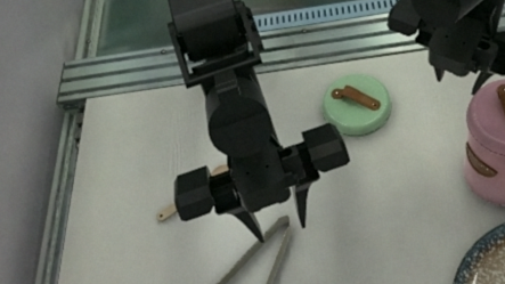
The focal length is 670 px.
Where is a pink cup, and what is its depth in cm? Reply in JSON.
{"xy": [499, 180], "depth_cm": 89.5}
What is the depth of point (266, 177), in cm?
64.0
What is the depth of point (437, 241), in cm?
93.0
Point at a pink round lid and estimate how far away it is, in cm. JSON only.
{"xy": [491, 120], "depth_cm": 84.8}
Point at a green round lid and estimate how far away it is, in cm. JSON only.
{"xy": [366, 105], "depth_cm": 105.1}
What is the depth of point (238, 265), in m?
0.94
